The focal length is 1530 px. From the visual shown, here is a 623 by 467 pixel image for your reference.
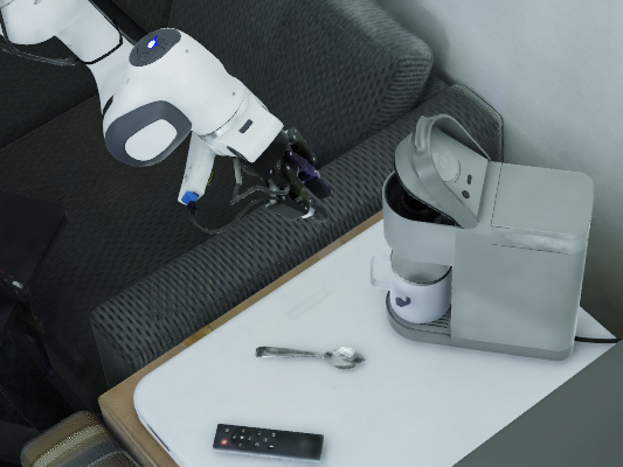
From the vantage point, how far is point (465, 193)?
1.969 metres

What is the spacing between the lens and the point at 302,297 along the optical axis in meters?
2.272

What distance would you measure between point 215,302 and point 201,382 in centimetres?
20.1

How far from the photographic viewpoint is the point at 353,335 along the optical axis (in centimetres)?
222.3

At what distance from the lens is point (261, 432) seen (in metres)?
2.109

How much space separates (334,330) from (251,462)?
246mm

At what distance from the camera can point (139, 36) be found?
2.995m

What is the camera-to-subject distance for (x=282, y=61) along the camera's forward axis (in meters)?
2.626

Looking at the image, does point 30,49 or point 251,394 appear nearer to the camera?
point 251,394

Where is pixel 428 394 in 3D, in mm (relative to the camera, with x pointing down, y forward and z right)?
(226, 2153, 165)

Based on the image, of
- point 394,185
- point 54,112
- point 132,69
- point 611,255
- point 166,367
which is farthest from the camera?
point 54,112

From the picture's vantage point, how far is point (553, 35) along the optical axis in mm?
2309

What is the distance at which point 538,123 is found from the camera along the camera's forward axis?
8.133 feet

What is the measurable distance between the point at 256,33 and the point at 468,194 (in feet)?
2.649

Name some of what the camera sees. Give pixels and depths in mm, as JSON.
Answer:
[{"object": "silver spoon", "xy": [344, 354], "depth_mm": 2200}, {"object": "gray coffee machine", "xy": [518, 244], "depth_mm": 1981}, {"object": "black remote control", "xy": [306, 451], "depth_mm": 2088}]

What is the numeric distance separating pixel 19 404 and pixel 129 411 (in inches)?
33.32

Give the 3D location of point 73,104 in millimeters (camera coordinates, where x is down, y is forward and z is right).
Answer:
(-247, 2920, -456)

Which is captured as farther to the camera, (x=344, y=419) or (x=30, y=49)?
(x=30, y=49)
